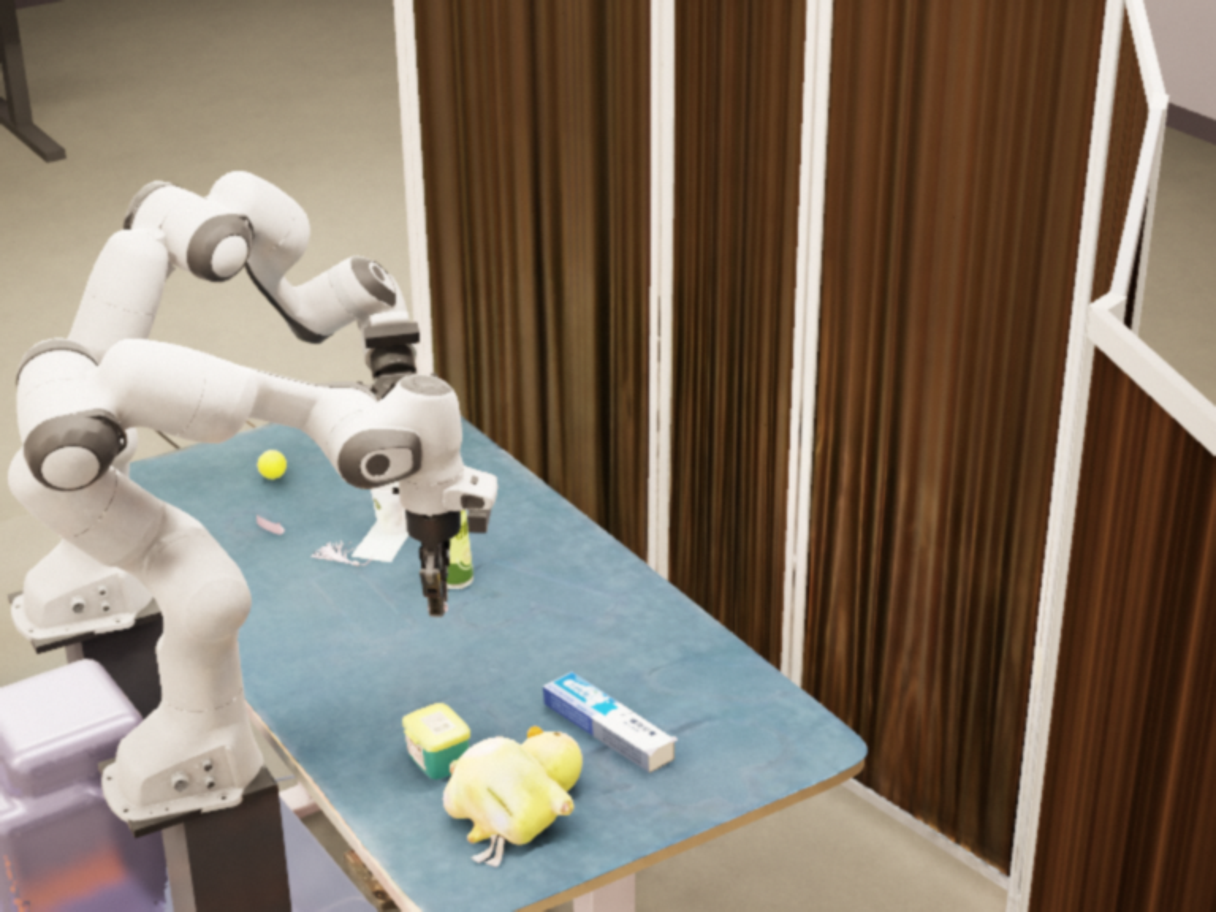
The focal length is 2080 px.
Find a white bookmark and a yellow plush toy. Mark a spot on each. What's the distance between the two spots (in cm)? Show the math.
White bookmark: at (380, 545), depth ≈ 348.0 cm
Yellow plush toy: at (505, 797), depth ≈ 278.5 cm
Gap in the image plane ≈ 39.2 cm
Depth gap = 348.0 − 278.5 = 69.5 cm
Distance = √(gap in the image plane² + depth gap²) = √(39.2² + 69.5²) = 79.8 cm
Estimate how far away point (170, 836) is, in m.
2.999
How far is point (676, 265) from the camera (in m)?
4.072
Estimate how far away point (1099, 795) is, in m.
2.043
